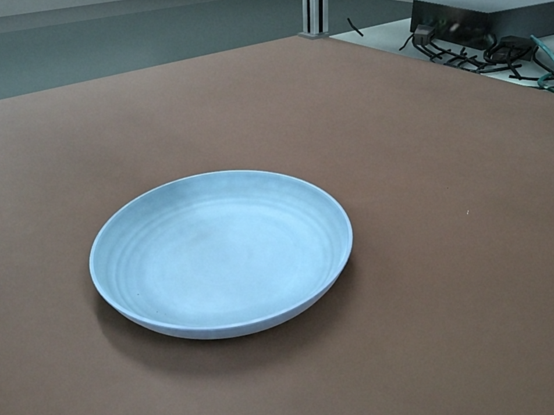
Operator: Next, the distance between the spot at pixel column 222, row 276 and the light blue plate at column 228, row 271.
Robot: Somewhere around 7 millimeters.
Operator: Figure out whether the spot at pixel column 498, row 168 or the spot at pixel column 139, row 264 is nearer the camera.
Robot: The spot at pixel column 139, row 264, by the look of it.
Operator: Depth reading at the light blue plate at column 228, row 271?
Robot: About 355 millimeters.
